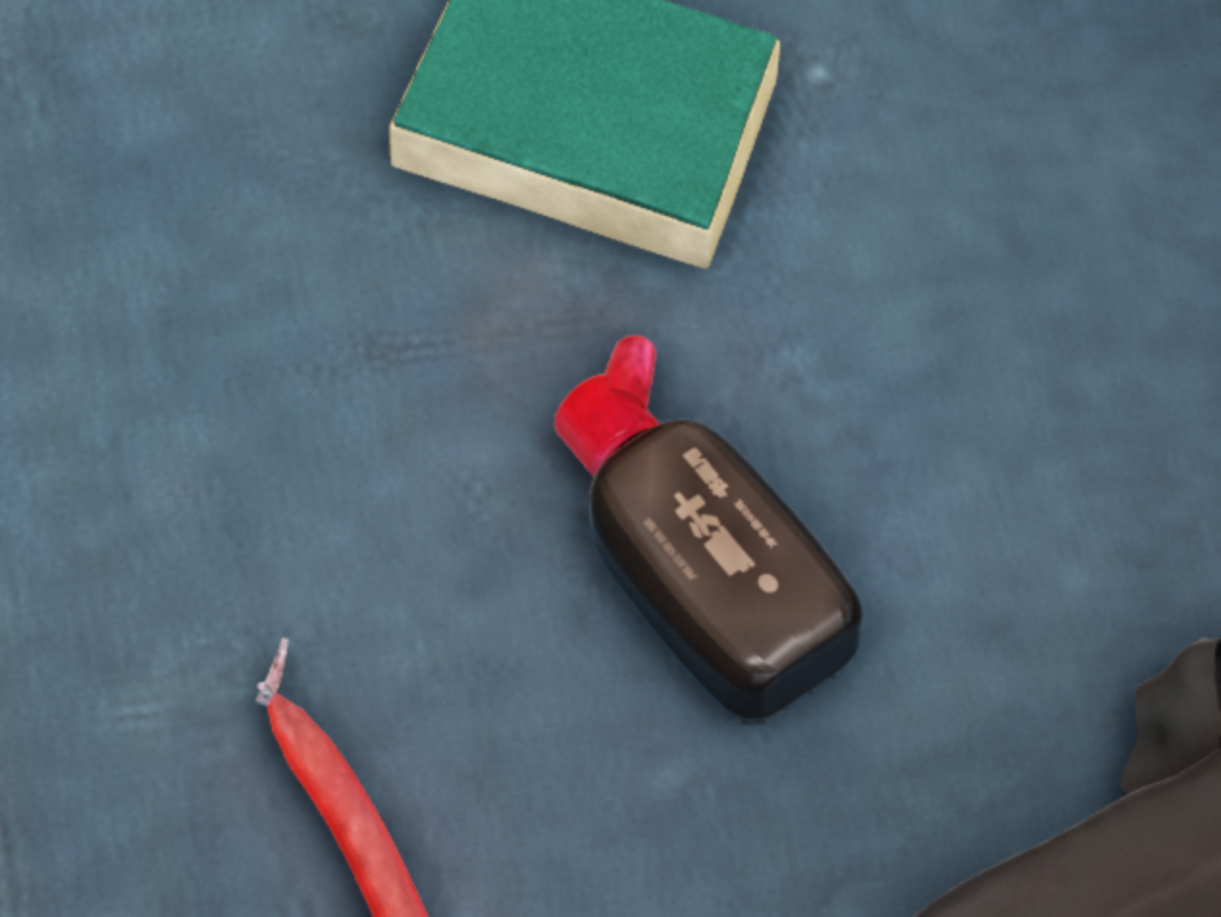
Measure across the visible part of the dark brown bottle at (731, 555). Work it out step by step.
Physical size ≈ 5.1 cm
Edges: (649, 624), (790, 506)
Size in the image = √((790 − 649)² + (624 − 506)²) = 184 px
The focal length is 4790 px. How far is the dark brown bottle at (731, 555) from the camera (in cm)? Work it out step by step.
Depth = focal length × physical size ÷ size in the image = 4790 × 5.1 ÷ 184 = 132.8 cm
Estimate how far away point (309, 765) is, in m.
1.315
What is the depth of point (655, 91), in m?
1.396
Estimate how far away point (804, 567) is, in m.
1.316
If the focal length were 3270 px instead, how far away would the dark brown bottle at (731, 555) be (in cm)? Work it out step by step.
Depth = focal length × physical size ÷ size in the image = 3270 × 5.1 ÷ 184 = 90.6 cm
